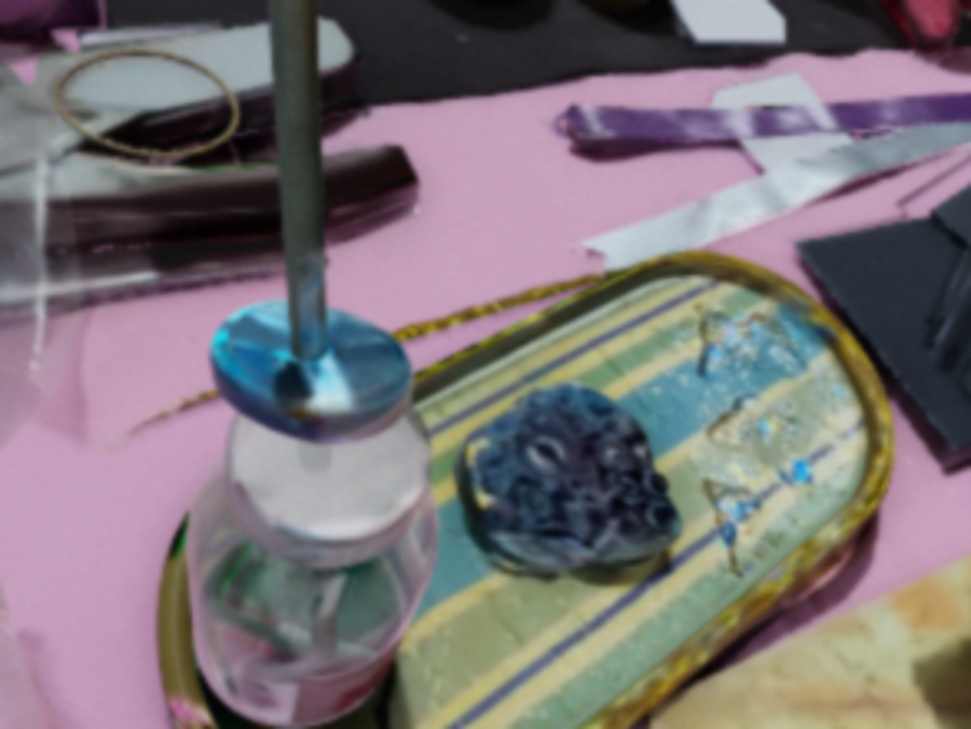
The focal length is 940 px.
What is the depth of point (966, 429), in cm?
32.1
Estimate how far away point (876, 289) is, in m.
0.351
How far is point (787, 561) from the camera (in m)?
0.275
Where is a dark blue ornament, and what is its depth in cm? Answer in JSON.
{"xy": [548, 508], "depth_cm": 25.2}
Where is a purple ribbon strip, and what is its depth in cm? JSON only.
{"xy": [657, 127], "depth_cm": 37.0}
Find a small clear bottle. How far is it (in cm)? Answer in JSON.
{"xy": [313, 568], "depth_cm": 15.4}
